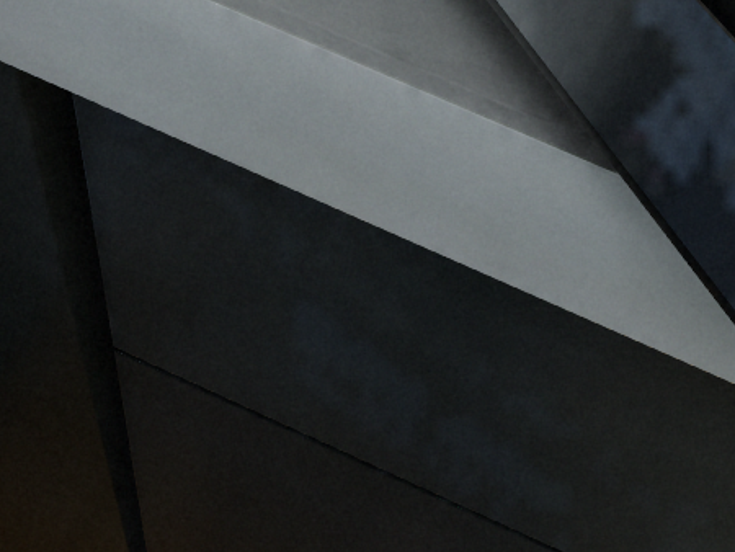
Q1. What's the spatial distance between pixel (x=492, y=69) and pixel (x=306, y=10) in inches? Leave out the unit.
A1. 1.2

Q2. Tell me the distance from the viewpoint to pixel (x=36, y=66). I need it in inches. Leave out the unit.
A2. 6.6

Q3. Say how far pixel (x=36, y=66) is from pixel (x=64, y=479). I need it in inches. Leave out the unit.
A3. 13.0

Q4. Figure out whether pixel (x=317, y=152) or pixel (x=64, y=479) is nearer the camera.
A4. pixel (x=317, y=152)

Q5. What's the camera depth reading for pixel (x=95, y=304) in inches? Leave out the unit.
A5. 11.7

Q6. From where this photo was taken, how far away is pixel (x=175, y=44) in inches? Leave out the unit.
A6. 5.8

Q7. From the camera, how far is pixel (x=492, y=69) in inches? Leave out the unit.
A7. 5.4

